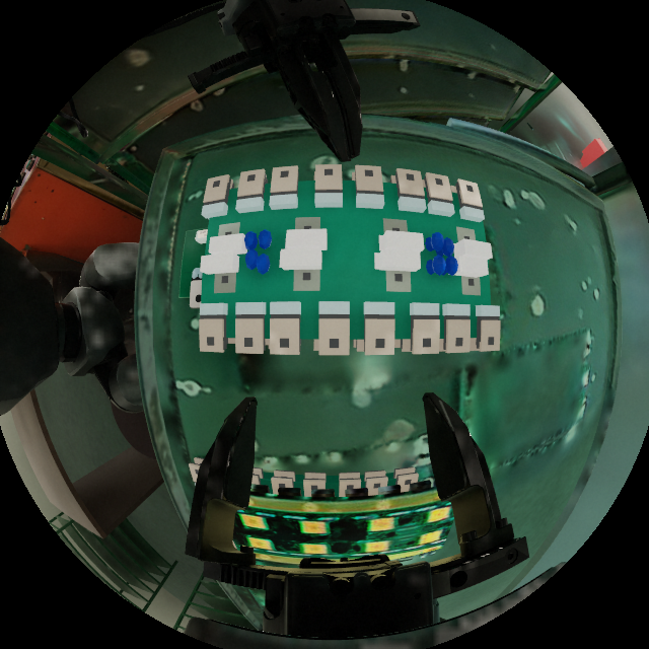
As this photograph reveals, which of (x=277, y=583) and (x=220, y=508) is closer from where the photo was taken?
(x=277, y=583)

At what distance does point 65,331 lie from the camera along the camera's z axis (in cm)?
18.2

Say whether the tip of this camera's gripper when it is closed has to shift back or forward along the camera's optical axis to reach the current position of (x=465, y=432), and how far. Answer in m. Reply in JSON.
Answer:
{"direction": "back", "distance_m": 0.034}

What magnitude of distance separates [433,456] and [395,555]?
0.430ft

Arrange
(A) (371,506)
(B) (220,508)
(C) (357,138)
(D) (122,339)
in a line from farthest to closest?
(D) (122,339), (A) (371,506), (C) (357,138), (B) (220,508)

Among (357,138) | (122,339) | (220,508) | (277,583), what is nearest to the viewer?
(277,583)

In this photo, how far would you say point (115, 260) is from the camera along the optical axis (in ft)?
0.98

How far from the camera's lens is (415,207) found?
108 mm

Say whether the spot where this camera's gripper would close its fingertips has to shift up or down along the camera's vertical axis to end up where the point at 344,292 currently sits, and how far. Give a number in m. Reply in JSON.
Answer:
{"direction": "up", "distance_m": 0.053}

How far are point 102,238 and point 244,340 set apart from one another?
0.90 metres

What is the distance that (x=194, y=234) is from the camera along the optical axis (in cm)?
13.5

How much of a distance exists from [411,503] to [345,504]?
1.77 inches

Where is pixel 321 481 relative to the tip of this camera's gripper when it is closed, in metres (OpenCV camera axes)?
(-0.011, 0.066, 0.022)

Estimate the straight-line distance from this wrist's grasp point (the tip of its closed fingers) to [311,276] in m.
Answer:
0.06

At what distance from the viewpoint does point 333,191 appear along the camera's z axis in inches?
4.32

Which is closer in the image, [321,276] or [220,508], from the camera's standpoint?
[220,508]

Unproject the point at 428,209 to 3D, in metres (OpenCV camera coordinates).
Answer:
(0.059, -0.065, 0.113)

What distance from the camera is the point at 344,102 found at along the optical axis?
0.08 metres

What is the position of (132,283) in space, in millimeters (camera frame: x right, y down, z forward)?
(-375, -80, 344)

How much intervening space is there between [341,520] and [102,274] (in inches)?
19.16

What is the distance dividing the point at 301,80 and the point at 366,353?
0.14 m

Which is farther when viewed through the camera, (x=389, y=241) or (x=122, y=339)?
(x=122, y=339)

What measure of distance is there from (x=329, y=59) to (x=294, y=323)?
14.1 cm

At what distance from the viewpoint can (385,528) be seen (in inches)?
4.65

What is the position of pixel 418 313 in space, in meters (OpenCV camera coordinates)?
(0.046, -0.005, 0.109)

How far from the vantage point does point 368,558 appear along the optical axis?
65 mm

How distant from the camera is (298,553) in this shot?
12.1cm
